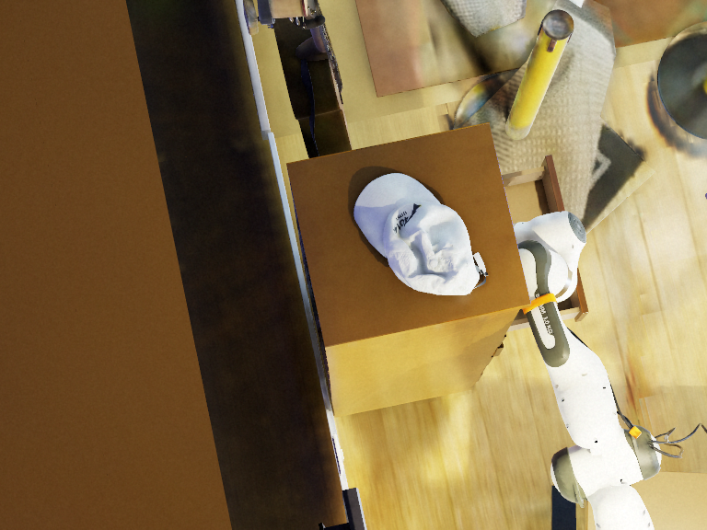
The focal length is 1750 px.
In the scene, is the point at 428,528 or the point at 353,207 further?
the point at 428,528

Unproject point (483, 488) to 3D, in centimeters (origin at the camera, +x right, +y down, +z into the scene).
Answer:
(35.4, 60.6, 474.3)

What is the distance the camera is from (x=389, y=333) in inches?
130.69

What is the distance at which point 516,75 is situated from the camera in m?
4.886

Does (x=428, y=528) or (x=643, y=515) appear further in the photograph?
(x=428, y=528)

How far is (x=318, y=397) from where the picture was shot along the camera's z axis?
188.44 inches

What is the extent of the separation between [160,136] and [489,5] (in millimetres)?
1000

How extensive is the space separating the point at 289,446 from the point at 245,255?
0.544 m

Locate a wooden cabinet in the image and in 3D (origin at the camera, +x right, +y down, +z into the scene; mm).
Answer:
(415, 357), at (134, 200, 3778)

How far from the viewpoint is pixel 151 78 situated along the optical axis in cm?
494.3

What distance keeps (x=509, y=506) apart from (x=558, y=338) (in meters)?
1.442

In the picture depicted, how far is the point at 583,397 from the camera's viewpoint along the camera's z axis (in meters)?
3.372

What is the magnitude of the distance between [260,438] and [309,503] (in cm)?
22.2

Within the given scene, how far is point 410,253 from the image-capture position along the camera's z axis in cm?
326.6

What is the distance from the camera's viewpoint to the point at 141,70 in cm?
494.8

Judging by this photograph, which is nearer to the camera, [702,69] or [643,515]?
[643,515]

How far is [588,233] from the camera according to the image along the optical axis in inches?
191.59

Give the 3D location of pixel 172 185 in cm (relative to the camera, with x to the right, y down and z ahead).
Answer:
(-50.5, -22.2, 489.0)

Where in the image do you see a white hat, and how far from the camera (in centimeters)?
(415,221), 328.4 centimeters
